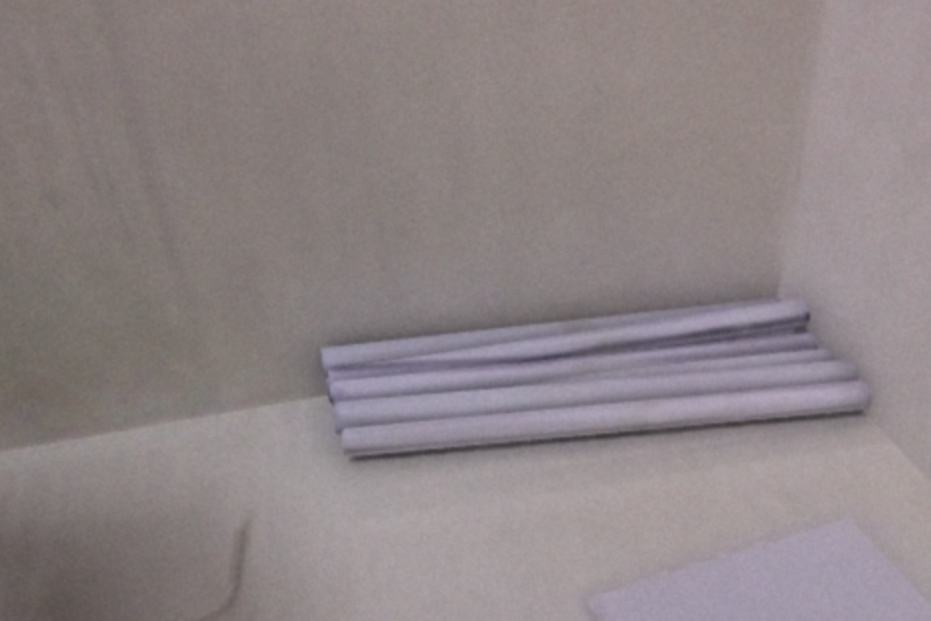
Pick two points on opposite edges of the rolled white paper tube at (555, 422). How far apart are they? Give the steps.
Real size ≈ 20.9 cm
Endpoints: (341, 442), (871, 393)
Size in pixels = √((871 - 341)² + (442 - 393)²) = 532 px
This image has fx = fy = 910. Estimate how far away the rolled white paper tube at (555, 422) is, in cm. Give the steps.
Depth = focal length × real size / size in pixels = 910 × 20.9 / 532 = 35.8 cm
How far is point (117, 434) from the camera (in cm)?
39.9
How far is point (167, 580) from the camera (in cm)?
32.6
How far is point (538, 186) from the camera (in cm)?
36.2
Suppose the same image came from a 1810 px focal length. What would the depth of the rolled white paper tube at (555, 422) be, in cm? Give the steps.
Depth = focal length × real size / size in pixels = 1810 × 20.9 / 532 = 71.1 cm
